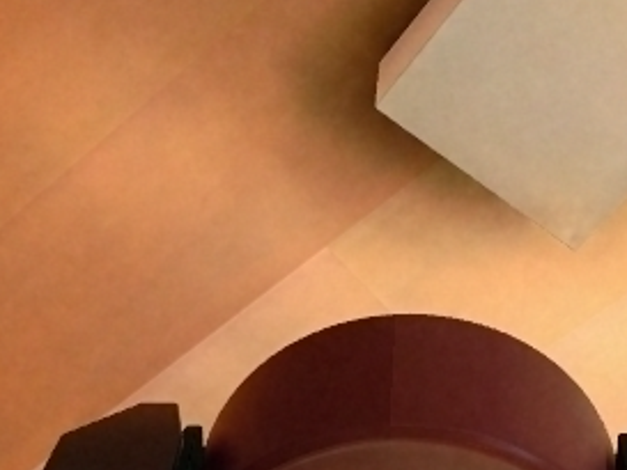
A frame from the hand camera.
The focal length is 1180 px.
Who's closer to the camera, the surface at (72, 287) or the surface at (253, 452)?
The surface at (253, 452)

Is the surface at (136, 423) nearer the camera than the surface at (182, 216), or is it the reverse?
The surface at (136, 423)

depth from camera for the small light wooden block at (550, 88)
0.126 meters

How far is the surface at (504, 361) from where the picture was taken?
0.102 meters

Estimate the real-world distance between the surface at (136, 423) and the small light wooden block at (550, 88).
0.056 meters

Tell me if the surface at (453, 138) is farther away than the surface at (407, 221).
No

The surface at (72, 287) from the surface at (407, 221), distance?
0.046 meters

